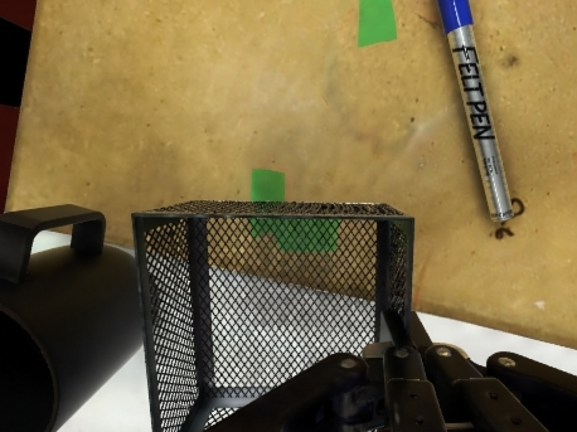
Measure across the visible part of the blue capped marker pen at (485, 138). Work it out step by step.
Actual size ≈ 11.8 cm
Endpoints: (458, 27), (505, 220)
Size in the image = √((505 - 458)² + (220 - 27)²) = 199 px
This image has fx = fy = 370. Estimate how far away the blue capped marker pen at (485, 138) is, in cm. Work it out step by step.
Distance = focal length · actual size / size in the image = 370 · 11.8 / 199 = 21.9 cm
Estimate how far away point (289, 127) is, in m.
0.237
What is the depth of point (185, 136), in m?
0.236
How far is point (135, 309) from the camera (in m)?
0.208
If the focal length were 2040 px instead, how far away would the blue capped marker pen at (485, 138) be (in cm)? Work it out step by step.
Distance = focal length · actual size / size in the image = 2040 · 11.8 / 199 = 121.0 cm
